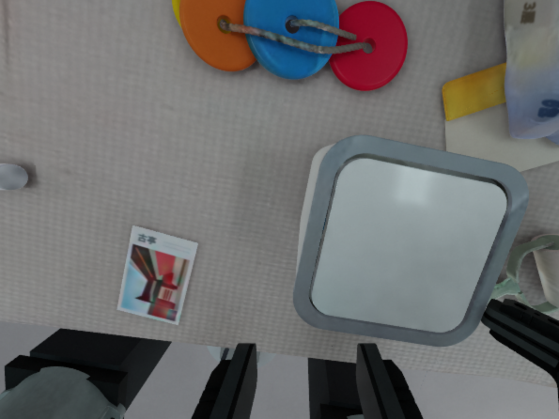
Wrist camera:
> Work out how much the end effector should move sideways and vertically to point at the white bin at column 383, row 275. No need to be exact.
Right: 2 inches, up: 0 inches
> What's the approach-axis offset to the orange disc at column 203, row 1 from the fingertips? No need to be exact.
7 inches
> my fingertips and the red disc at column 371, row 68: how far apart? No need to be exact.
12 inches
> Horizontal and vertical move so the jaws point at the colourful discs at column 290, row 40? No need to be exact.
Left: 1 inch, up: 8 inches
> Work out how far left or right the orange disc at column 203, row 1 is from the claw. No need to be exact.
Left: 4 inches
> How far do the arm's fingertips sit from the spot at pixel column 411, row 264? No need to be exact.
4 inches
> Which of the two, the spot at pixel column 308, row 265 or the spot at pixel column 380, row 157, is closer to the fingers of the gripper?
The spot at pixel column 308, row 265
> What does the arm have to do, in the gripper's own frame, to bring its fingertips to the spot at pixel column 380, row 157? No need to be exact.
Right: 4 inches, up: 3 inches, forward: 9 inches
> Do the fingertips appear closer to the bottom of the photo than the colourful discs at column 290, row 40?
Yes
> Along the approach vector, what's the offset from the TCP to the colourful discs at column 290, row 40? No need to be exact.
7 inches
